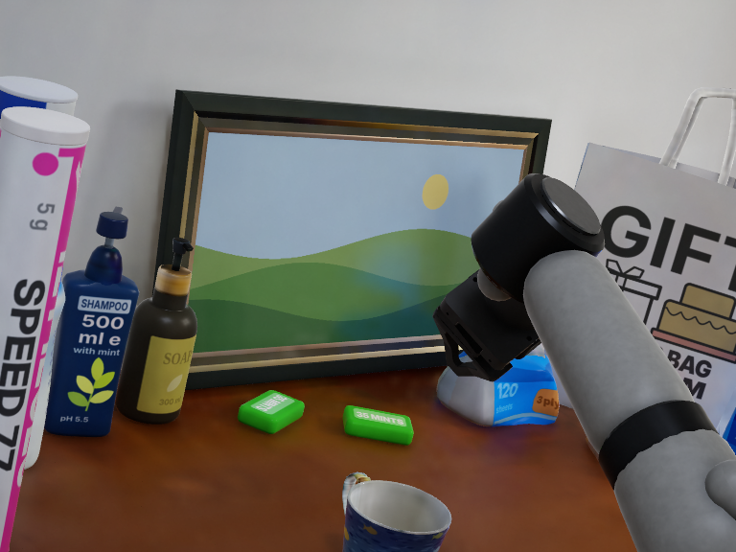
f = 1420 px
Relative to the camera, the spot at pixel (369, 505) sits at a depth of 1.28 meters.
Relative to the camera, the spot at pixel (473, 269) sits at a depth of 1.92 meters.
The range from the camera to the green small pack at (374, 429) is 1.63 meters.
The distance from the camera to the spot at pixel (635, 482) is 0.74 meters.
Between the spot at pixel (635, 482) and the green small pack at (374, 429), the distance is 0.90 meters.
